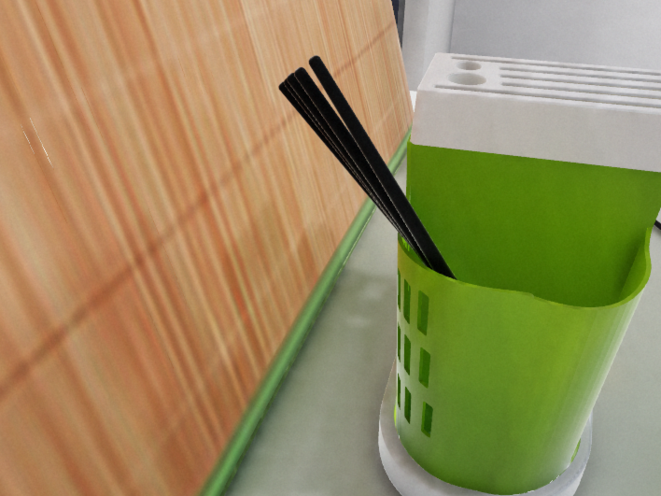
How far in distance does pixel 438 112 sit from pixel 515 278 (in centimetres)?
9.5

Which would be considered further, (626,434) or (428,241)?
(626,434)

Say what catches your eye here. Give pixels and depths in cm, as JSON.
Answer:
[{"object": "white cutlery insert", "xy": [496, 116], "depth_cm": 28.3}, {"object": "green cutlery caddy", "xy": [462, 346], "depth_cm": 25.6}, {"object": "black chopstick", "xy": [406, 208], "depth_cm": 24.2}]

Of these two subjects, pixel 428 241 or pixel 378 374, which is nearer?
pixel 428 241

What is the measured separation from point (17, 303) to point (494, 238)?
214mm

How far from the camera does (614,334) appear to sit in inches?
10.24

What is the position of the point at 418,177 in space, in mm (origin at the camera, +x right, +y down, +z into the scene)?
(43, -34, 308)

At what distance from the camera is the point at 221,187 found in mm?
347

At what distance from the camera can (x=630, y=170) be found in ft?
0.920

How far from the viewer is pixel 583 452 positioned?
32.6cm

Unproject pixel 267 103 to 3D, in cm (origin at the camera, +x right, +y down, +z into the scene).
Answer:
(-4.1, -9.4, 40.9)

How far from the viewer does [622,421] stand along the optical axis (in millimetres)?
375

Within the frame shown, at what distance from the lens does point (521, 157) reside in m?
0.290

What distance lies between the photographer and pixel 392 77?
0.690 meters

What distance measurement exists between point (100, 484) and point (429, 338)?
0.472 ft

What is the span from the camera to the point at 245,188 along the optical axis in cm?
37.2

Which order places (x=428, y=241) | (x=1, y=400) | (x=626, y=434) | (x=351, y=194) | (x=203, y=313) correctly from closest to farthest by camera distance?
(x=1, y=400) < (x=428, y=241) < (x=203, y=313) < (x=626, y=434) < (x=351, y=194)
